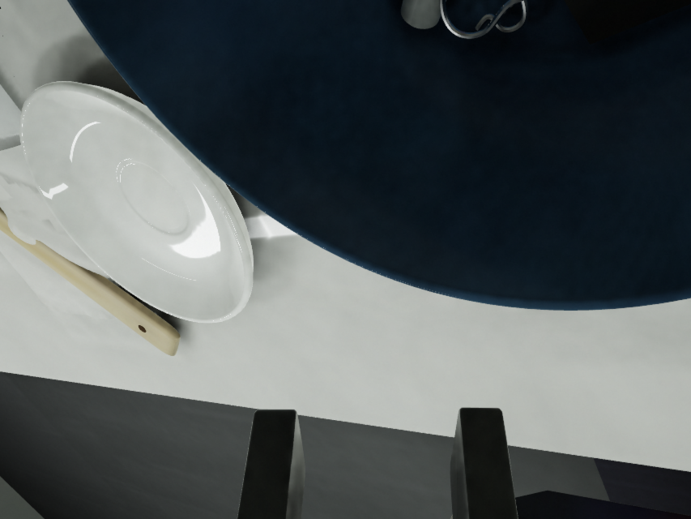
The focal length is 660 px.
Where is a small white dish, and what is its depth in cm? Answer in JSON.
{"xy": [116, 178], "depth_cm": 29.2}
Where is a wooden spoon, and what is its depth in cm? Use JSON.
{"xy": [125, 315], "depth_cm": 36.5}
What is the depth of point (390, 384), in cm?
29.9
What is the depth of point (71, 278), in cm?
37.0
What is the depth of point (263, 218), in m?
0.267
